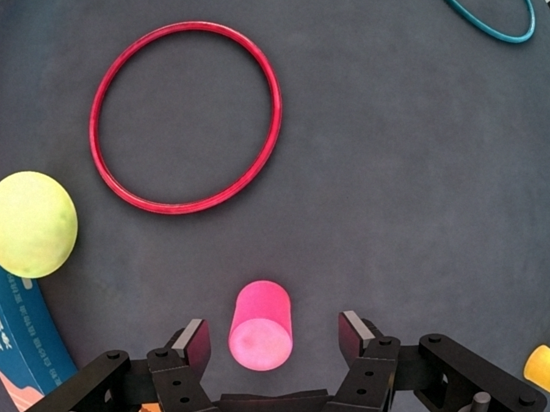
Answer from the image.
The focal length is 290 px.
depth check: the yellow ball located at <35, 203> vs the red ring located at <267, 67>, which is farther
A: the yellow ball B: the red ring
B

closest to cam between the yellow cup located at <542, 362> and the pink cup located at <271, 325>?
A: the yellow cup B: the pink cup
B

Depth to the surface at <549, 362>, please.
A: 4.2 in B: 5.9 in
B

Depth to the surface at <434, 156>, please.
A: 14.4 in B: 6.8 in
B

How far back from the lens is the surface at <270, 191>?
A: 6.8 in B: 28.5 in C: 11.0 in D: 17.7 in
A

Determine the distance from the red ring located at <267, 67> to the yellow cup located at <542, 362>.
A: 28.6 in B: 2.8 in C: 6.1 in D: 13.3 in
D

